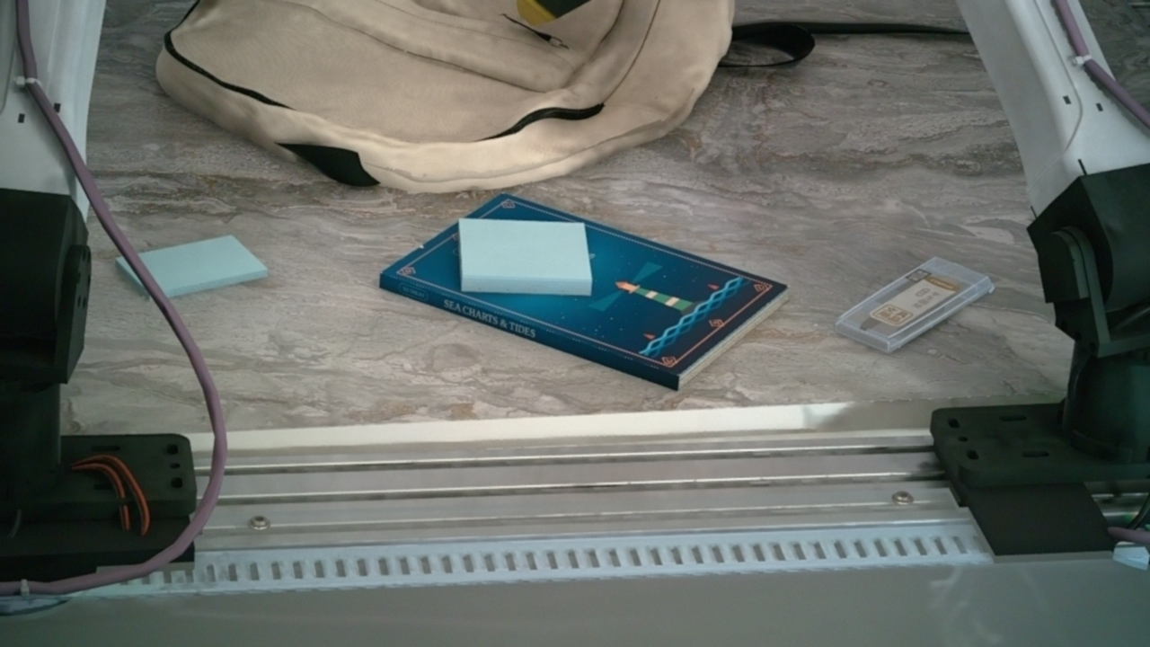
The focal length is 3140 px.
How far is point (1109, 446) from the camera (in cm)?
170.2
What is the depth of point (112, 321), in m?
1.813
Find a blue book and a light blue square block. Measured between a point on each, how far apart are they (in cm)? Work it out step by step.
Blue book: at (647, 310), depth ≈ 184.8 cm
Light blue square block: at (499, 263), depth ≈ 186.4 cm
Gap in the image plane ≈ 9.1 cm
Depth gap = 186.4 − 184.8 = 1.6 cm
Total distance = √(gap in the image plane² + depth gap²) = √(9.1² + 1.6²) = 9.2 cm
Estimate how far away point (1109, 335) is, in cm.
167.1
